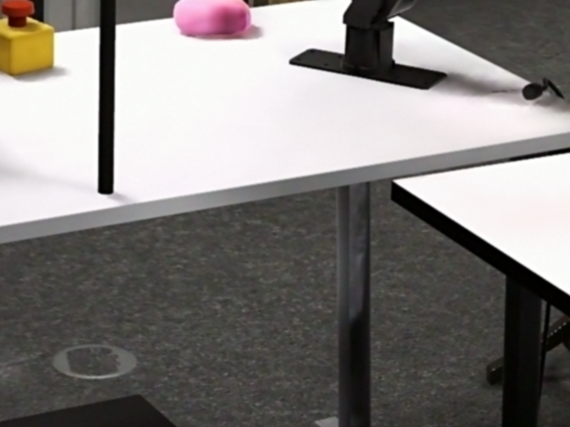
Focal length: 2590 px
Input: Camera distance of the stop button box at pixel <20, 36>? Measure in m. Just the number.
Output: 3.25
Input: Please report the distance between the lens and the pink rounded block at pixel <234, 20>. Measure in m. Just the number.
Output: 3.44
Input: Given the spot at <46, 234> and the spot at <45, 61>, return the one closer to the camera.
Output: spot at <46, 234>
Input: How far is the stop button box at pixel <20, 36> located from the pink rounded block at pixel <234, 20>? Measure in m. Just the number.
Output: 0.33
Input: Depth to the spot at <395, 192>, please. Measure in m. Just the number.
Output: 3.01
